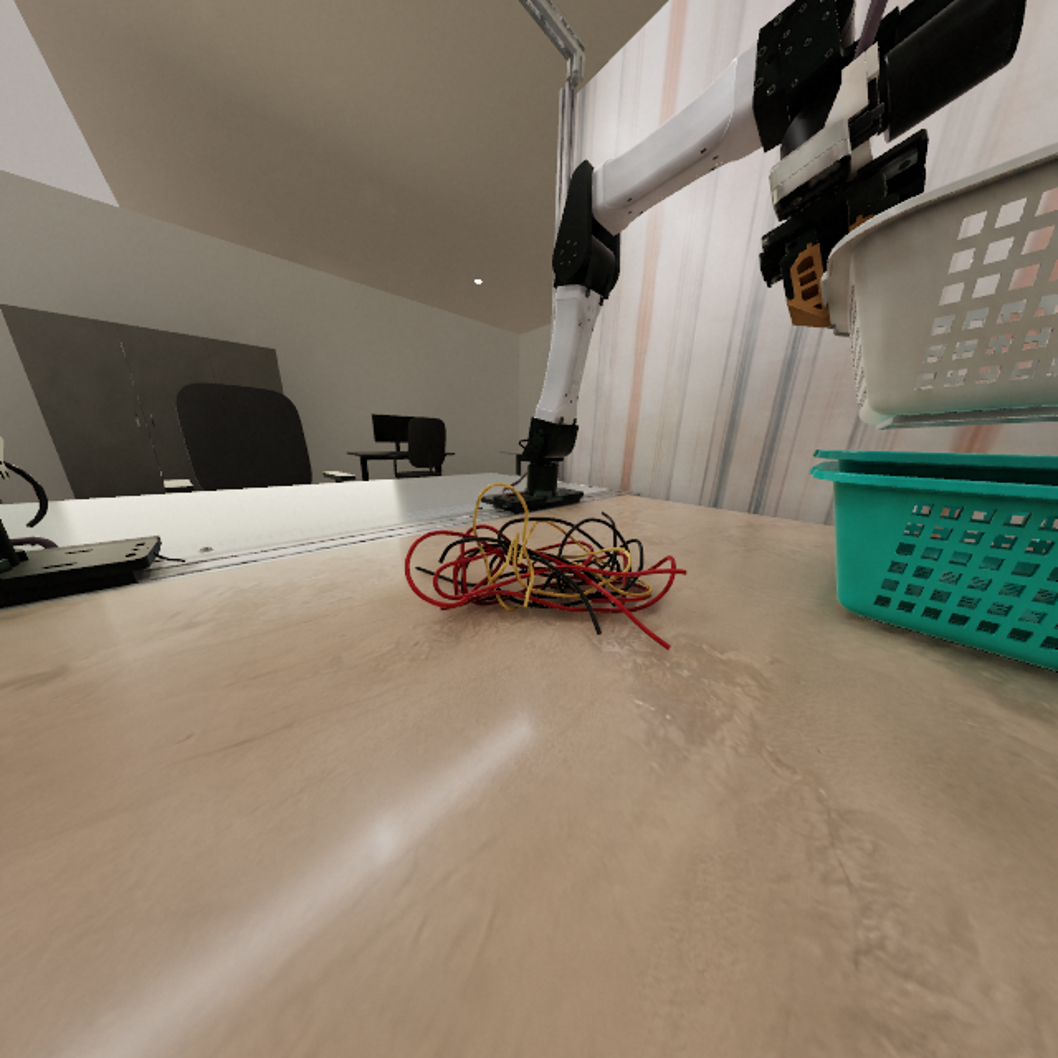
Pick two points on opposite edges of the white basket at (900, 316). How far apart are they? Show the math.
True span ≈ 12.2 cm
Edges: (937, 186), (948, 426)
Span in pixels = √((948 - 937)² + (426 - 186)²) = 240 px
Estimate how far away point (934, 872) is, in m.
0.093
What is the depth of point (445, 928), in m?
0.080
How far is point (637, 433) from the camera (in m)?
0.785
